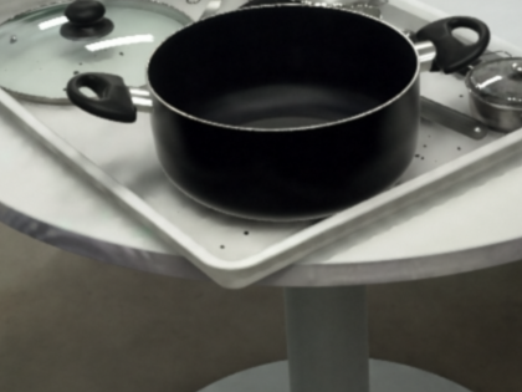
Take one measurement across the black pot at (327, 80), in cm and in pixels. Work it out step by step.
Real span ≈ 30.4 cm
Edge pixels: (67, 96), (419, 122)
Span in the image = sqrt((419 - 67)^2 + (122 - 96)^2) = 353 px
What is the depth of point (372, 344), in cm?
213.5
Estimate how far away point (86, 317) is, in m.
2.259
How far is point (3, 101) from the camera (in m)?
1.381
